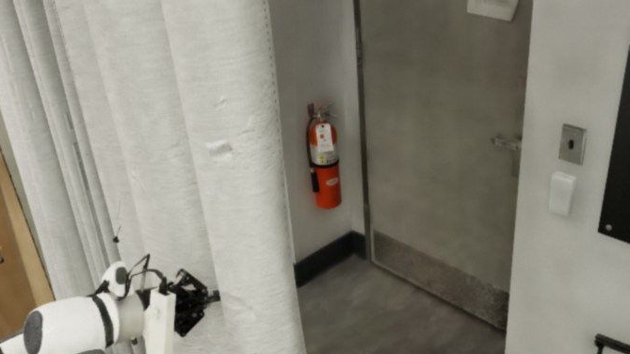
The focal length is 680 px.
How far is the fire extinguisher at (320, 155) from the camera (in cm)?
323.6
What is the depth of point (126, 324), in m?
1.111
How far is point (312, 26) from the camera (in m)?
2.932
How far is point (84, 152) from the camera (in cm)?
152.5
